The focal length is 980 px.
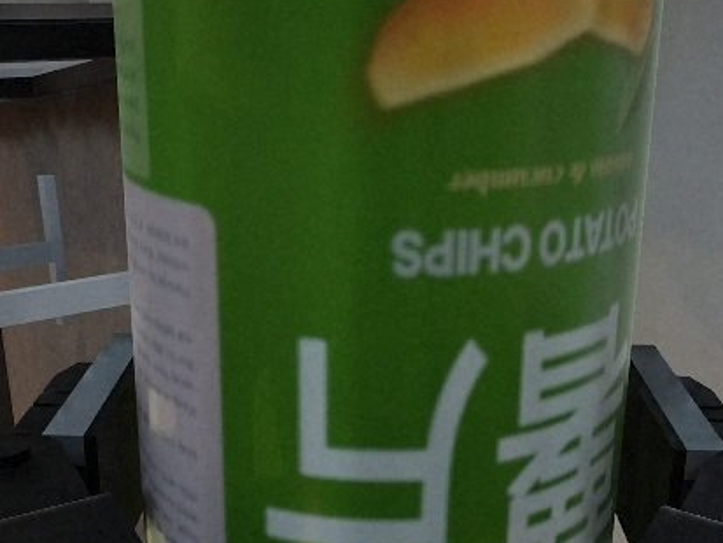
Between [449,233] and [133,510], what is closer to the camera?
[449,233]

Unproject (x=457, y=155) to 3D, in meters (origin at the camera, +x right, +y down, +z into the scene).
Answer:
(0.009, -0.011, 0.096)

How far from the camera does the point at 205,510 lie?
11.5 centimetres

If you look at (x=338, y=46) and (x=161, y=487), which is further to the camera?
(x=161, y=487)

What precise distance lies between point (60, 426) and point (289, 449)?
0.106 feet

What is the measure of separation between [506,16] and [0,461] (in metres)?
0.07

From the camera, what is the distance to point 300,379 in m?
0.10

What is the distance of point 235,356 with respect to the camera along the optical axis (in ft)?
0.35

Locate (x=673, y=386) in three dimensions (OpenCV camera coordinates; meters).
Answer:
(0.043, 0.016, 0.134)

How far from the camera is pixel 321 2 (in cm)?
9.1

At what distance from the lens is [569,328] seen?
4.22 inches

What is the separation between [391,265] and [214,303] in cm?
2.1

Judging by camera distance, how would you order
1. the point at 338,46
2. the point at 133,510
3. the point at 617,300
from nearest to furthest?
the point at 338,46 → the point at 617,300 → the point at 133,510

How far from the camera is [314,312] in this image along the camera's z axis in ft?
0.33

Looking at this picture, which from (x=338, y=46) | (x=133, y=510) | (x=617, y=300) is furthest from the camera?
(x=133, y=510)

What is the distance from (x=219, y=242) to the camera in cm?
10.3

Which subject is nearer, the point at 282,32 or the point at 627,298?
the point at 282,32

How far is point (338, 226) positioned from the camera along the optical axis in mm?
97

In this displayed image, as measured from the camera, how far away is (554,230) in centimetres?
10.2

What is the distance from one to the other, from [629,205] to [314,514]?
49 millimetres

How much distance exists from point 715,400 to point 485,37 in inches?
2.88

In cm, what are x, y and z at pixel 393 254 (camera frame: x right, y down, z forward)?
(0.3, -0.2, 9.8)

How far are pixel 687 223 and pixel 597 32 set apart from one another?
17.2 centimetres
